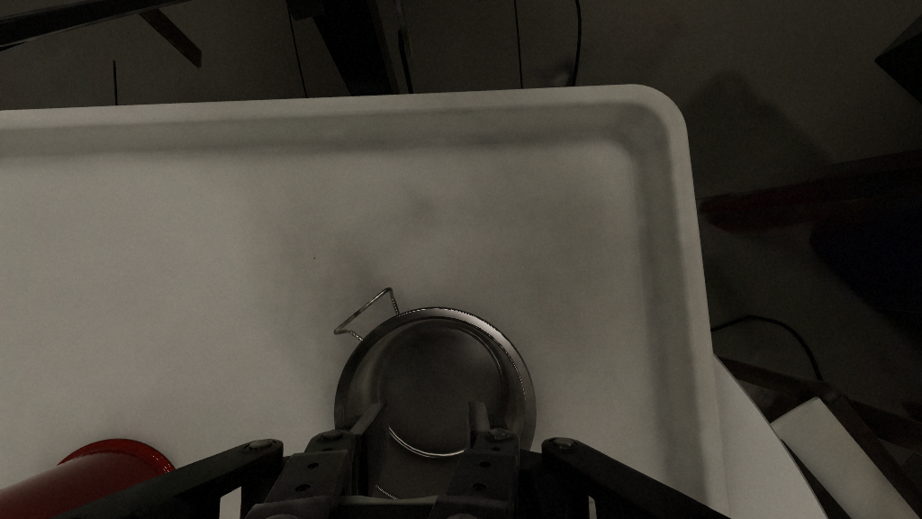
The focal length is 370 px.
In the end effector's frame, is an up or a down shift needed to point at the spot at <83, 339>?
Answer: up
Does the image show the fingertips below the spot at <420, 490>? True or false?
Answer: false
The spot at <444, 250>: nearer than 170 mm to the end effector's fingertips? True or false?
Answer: true
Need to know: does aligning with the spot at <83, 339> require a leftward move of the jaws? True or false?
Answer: true
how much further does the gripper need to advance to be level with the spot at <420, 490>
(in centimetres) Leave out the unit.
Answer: 4.4
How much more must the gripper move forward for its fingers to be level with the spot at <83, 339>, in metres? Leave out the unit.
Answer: 0.076
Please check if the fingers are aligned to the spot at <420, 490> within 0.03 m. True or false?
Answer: false
